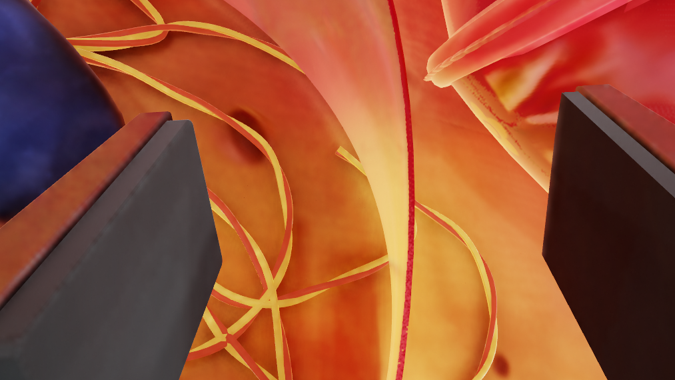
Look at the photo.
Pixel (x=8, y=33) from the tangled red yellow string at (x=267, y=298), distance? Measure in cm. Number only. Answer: 11.0
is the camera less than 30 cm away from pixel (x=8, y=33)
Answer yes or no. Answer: Yes
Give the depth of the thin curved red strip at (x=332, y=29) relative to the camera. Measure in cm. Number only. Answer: 15.7
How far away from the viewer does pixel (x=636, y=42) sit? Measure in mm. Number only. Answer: 120
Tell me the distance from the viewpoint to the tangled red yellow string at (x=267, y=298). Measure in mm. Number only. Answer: 191
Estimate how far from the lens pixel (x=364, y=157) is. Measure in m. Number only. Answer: 0.207
